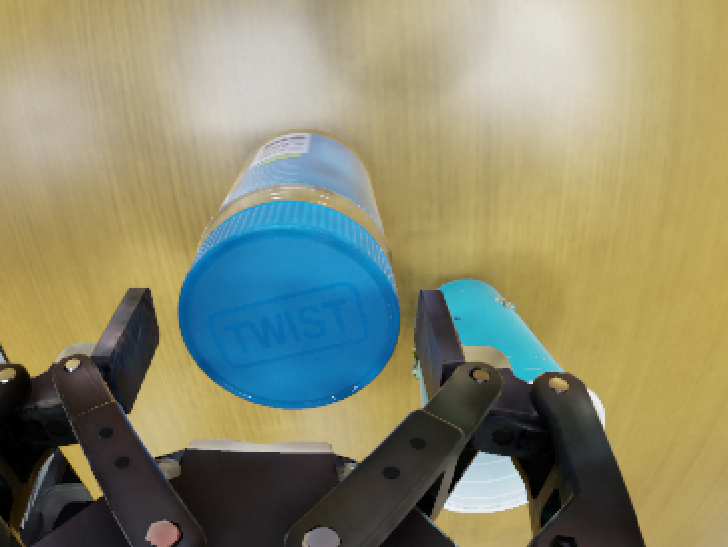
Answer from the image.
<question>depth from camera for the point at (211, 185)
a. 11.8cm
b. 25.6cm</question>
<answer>b. 25.6cm</answer>
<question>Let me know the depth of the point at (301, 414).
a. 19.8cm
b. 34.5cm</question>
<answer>b. 34.5cm</answer>
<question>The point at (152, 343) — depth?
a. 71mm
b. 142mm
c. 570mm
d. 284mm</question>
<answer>b. 142mm</answer>
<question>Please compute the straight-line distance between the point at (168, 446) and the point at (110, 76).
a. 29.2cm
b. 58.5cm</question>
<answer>a. 29.2cm</answer>
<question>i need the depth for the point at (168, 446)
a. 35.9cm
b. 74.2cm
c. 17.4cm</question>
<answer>a. 35.9cm</answer>
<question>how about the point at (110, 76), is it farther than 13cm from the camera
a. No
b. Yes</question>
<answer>b. Yes</answer>
